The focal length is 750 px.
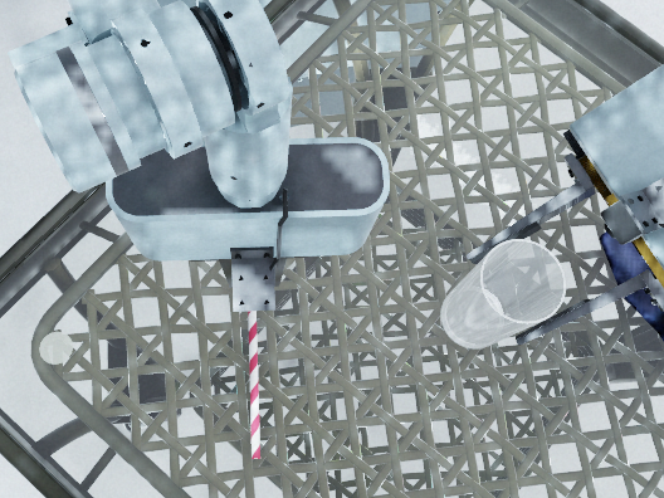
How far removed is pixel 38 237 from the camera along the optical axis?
1.962 feet

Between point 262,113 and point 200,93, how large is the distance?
0.05 meters

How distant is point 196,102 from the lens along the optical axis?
0.901ft

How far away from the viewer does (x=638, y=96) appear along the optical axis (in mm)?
492

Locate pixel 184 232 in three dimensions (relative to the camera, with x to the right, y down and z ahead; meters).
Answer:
(-0.085, -0.010, 0.433)

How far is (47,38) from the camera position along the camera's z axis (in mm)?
289

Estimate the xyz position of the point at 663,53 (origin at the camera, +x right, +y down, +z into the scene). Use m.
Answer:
(0.303, -0.179, 0.700)

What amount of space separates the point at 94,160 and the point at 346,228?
0.20m

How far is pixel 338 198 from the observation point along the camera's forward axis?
426 millimetres

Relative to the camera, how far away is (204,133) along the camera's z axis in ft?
0.95

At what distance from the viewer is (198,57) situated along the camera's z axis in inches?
10.63

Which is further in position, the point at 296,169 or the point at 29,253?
the point at 29,253

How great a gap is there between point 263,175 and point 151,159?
0.09 meters

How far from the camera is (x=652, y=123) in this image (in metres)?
0.49

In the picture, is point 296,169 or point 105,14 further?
point 296,169

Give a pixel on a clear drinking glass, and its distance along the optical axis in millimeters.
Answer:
(484, 297), 496 millimeters

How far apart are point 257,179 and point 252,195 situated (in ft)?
0.07

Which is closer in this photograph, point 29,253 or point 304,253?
point 304,253
